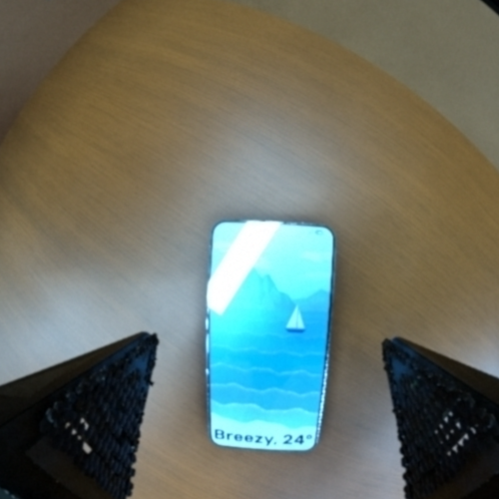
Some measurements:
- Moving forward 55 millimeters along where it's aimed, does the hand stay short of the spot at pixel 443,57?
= Yes.
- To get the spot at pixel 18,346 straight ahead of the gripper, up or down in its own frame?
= down
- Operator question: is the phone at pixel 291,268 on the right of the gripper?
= Yes.
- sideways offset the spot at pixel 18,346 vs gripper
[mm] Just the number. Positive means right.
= -225
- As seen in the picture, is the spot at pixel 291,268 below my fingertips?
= No.
